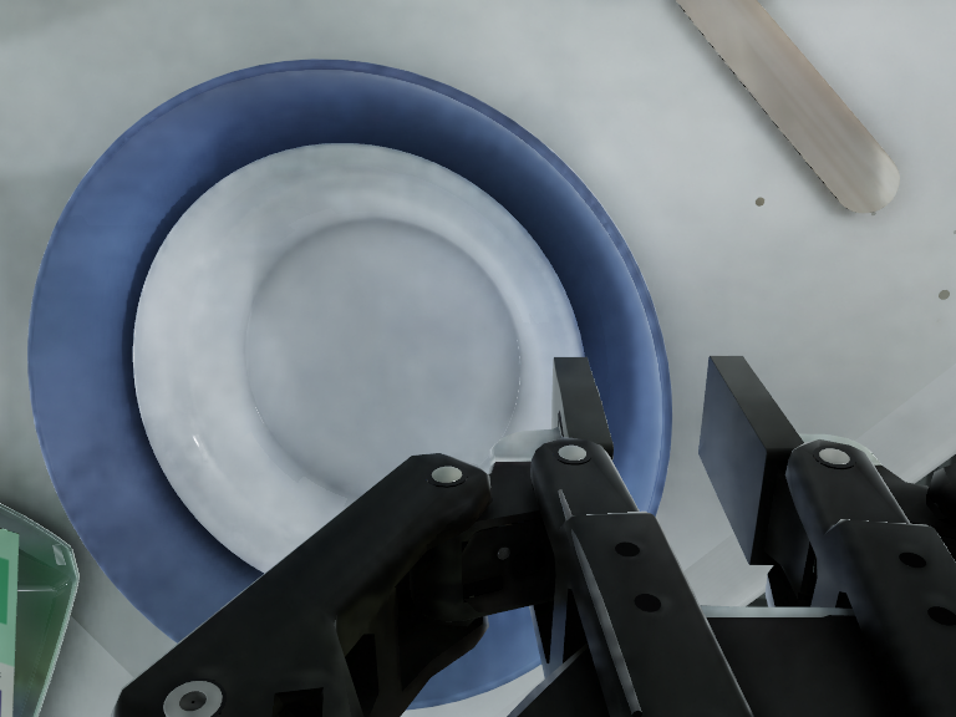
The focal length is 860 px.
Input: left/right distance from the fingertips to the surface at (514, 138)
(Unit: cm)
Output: 2.5 cm to the left
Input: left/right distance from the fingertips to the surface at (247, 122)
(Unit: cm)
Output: 9.7 cm to the left
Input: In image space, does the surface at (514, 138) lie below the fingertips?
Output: No
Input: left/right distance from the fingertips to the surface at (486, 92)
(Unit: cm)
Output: 3.2 cm to the left
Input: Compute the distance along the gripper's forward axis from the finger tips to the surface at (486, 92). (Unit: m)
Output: Around 0.111 m
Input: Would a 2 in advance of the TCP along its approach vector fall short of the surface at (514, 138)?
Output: Yes
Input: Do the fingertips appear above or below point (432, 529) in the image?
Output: Above
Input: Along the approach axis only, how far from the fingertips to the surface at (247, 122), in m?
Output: Around 0.085 m
